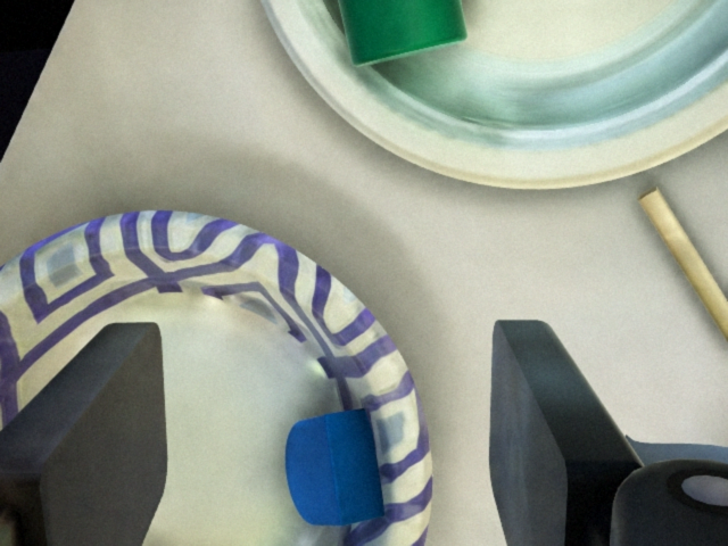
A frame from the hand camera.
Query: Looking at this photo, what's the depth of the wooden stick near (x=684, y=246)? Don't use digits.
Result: twenty-two centimetres
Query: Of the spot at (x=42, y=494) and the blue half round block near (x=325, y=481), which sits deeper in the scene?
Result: the blue half round block near (x=325, y=481)
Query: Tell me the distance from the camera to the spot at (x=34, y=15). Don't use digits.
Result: forty-three centimetres
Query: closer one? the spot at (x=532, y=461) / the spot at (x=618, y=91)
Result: the spot at (x=532, y=461)
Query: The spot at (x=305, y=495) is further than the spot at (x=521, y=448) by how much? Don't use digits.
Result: sixteen centimetres
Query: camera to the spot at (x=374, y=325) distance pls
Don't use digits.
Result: twenty-two centimetres
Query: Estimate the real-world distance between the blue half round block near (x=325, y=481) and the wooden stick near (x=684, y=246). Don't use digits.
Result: twelve centimetres
